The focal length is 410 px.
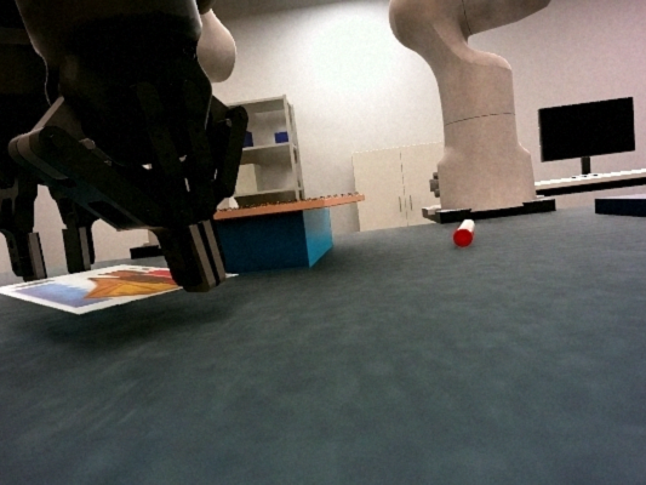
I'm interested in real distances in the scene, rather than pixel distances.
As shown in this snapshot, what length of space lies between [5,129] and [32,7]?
162mm

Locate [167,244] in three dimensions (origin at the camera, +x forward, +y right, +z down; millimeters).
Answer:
(220, -82, 1)

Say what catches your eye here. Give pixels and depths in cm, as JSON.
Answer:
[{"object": "white picture card", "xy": [103, 291], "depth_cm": 24.4}, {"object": "tan spiral notebook", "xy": [258, 209], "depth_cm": 35.8}]

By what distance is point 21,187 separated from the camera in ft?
0.97

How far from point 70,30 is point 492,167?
56.7cm

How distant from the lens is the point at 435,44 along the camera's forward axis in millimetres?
627

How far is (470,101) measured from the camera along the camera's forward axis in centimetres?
60.9

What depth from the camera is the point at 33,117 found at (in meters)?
0.31

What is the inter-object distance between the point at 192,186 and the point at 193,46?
0.08m

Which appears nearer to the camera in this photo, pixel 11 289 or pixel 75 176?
pixel 75 176

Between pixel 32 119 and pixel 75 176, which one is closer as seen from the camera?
pixel 75 176

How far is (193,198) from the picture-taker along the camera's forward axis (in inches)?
8.69

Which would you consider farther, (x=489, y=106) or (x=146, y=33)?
(x=489, y=106)

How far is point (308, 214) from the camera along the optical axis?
0.40 m

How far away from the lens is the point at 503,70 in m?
0.60

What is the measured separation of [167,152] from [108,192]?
0.04m

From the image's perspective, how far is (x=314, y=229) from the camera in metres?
0.42

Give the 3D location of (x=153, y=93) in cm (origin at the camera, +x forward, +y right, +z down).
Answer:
(19.0, -7.7, -6.8)
